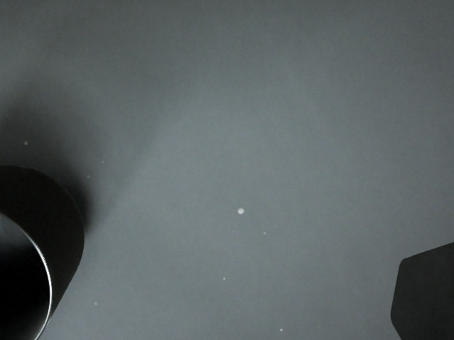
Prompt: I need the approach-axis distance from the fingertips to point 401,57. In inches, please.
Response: 4 inches

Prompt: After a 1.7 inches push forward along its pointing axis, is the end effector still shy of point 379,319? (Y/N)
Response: Y

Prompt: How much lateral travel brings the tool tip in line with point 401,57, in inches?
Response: 3 inches right

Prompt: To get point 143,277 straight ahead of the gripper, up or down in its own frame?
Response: down

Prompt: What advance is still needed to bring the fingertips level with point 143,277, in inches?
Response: 4 inches

